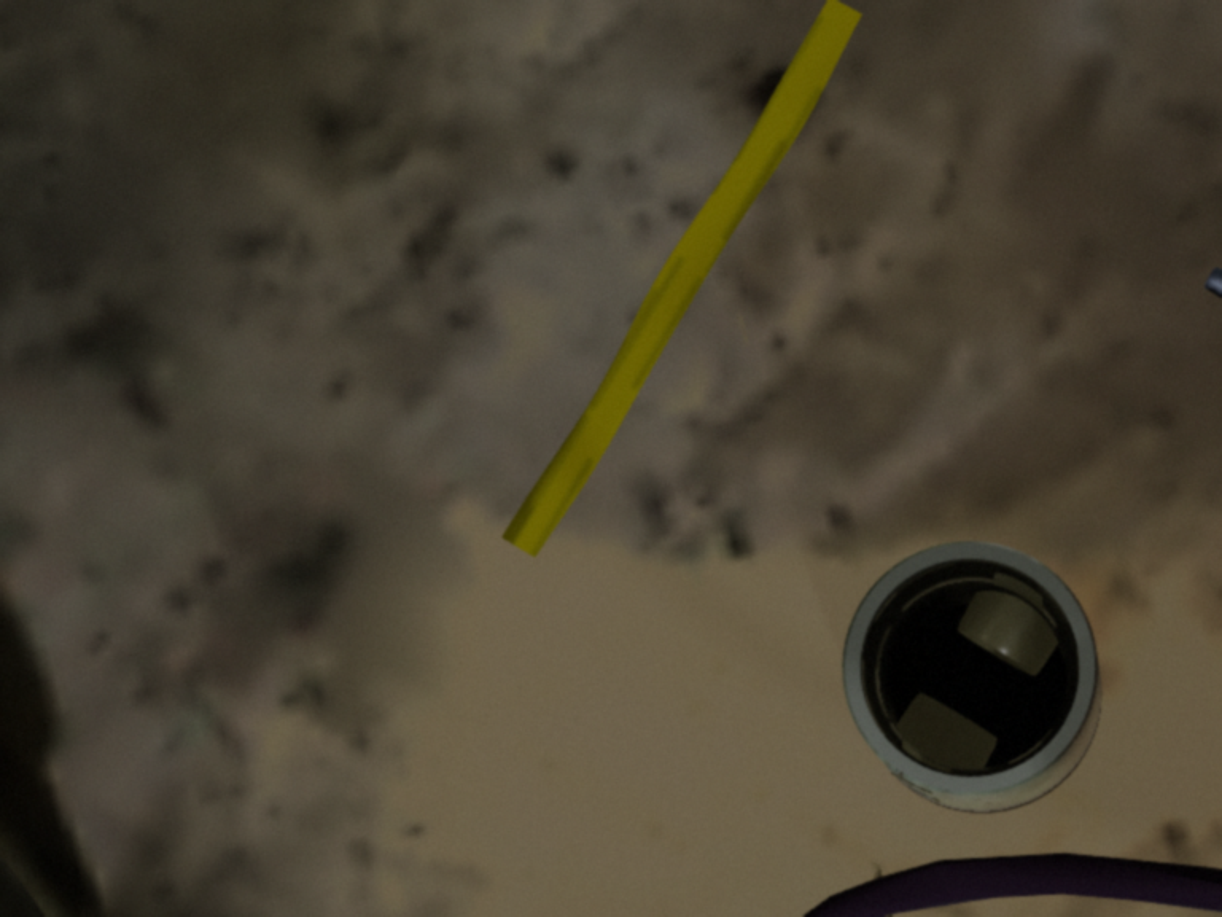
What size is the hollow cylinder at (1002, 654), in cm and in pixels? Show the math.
Actual span ≈ 6.0 cm
Opposite edges: (876, 755), (1075, 596)
Span in the image = √((1075 − 876)² + (755 − 596)²) = 255 px
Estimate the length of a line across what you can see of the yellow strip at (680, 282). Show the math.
Actual span ≈ 16.3 cm
Opposite edges: (518, 548), (849, 6)
Span in the image = √((849 − 518)² + (548 − 6)²) = 635 px
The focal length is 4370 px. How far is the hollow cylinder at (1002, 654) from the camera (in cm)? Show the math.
Depth = focal length × actual span / span in the image = 4370 × 6.0 / 255 = 102.8 cm
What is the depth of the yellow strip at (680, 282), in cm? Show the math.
Depth = focal length × actual span / span in the image = 4370 × 16.3 / 635 = 112.2 cm
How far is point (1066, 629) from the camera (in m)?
1.04
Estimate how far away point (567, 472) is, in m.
1.12
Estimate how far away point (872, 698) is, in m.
1.04
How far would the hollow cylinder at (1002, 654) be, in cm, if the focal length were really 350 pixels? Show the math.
Depth = focal length × actual span / span in the image = 350 × 6.0 / 255 = 8.2 cm
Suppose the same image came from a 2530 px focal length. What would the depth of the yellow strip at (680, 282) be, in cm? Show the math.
Depth = focal length × actual span / span in the image = 2530 × 16.3 / 635 = 64.9 cm
